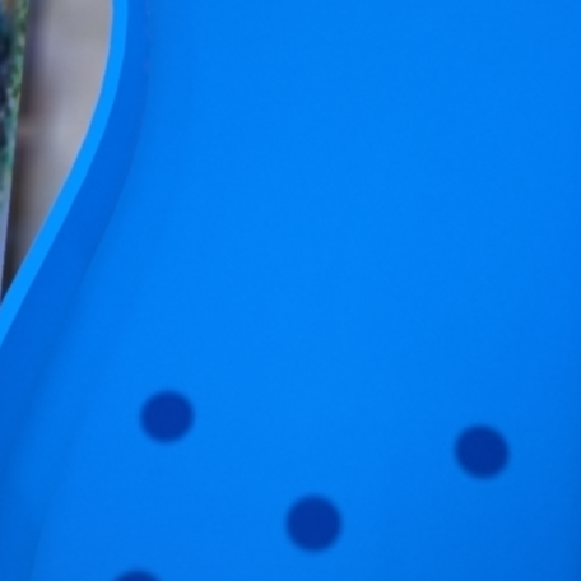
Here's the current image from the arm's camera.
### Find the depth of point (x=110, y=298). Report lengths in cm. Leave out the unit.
12.3

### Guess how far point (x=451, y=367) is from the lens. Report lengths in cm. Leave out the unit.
12.1

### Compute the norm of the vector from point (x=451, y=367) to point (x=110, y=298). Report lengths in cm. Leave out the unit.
3.7

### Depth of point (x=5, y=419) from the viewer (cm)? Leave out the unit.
11.2

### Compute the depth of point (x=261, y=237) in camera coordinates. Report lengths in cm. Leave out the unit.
12.9

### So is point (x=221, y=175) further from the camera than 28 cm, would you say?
No.

